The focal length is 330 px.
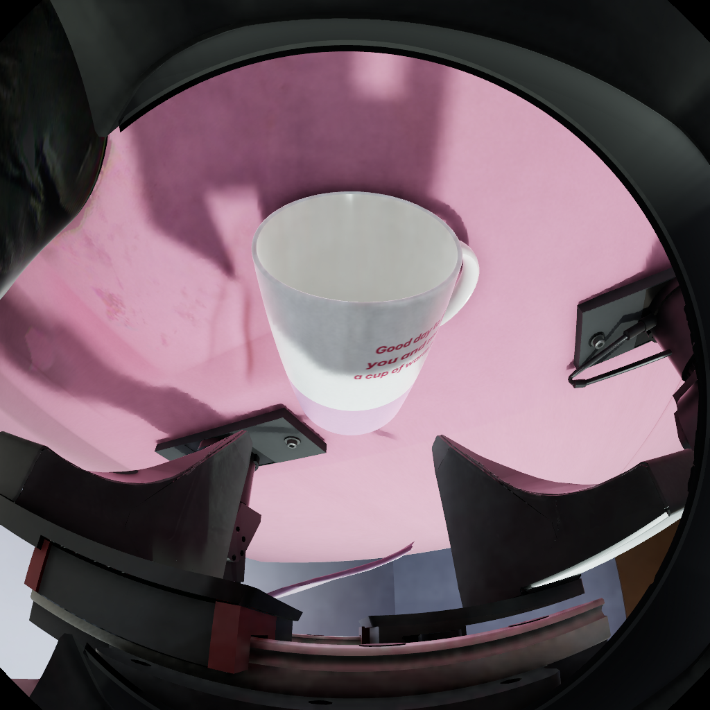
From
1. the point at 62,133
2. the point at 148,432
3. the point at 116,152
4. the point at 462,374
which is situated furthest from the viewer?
the point at 148,432

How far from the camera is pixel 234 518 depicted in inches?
4.68

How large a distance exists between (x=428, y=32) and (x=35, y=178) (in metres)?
0.190

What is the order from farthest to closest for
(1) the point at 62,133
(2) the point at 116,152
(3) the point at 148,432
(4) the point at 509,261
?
1. (3) the point at 148,432
2. (4) the point at 509,261
3. (2) the point at 116,152
4. (1) the point at 62,133

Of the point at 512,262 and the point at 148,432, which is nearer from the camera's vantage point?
the point at 512,262

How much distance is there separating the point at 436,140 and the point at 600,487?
0.149 metres

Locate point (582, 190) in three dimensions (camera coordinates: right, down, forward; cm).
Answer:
(13.0, -9.4, 13.8)

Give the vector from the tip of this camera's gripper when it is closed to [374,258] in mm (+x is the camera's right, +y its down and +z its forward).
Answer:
(17, -86, 27)

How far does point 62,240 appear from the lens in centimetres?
14.9

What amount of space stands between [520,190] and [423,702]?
0.190 meters

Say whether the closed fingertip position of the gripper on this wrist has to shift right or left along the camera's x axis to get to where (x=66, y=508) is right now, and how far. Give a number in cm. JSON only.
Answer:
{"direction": "left", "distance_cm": 4.5}

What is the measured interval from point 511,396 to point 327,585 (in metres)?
1.805

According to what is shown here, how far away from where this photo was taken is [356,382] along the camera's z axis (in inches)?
4.98

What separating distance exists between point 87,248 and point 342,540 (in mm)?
757

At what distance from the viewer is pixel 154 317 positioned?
0.203 m

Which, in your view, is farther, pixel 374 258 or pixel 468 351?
pixel 468 351

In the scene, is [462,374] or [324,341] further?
[462,374]

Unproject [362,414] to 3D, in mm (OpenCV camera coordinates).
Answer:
(4, 29, 154)

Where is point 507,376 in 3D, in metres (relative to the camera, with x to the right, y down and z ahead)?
(0.130, 0.019, 0.256)

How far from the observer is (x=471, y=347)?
22.8 centimetres

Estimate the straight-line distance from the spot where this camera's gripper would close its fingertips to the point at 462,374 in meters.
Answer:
0.143

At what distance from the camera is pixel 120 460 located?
0.406m

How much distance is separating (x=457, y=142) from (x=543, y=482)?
0.145 m

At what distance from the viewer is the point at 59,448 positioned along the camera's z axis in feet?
1.353

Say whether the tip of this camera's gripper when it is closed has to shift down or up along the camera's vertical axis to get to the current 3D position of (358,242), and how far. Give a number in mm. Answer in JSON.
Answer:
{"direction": "up", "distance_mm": 93}

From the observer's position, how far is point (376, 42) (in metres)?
0.011

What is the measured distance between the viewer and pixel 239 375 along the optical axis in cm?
25.0
